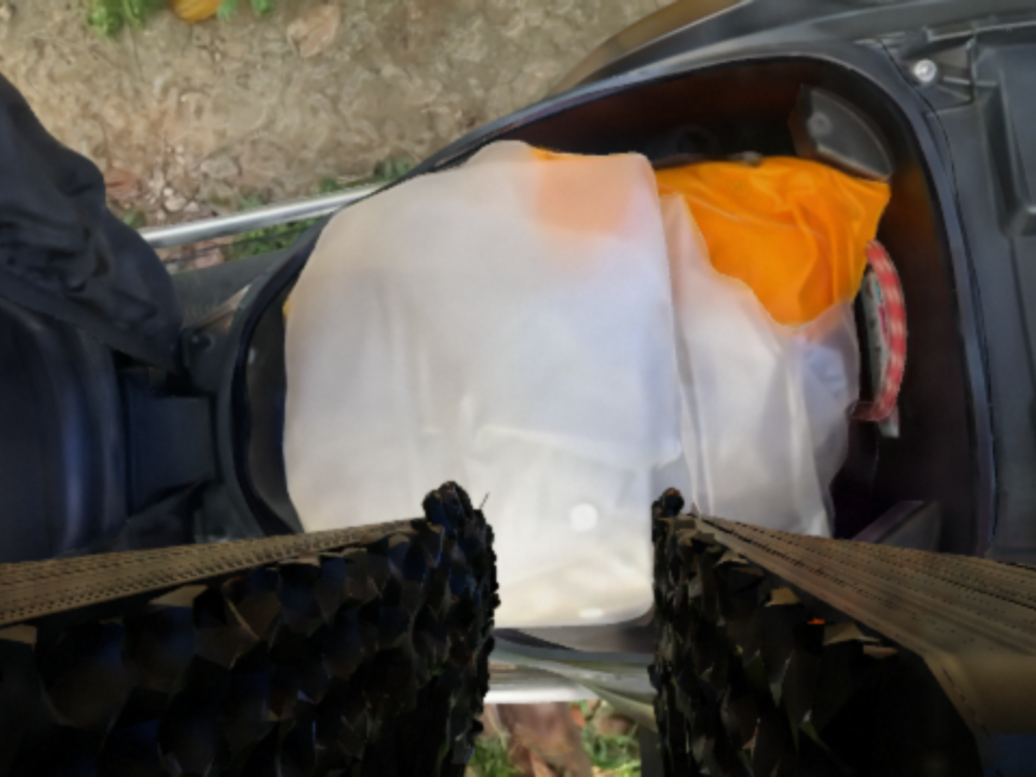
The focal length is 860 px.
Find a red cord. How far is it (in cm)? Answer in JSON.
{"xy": [879, 331], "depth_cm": 49.4}
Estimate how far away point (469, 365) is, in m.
0.401
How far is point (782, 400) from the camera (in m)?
0.432
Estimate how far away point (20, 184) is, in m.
0.361
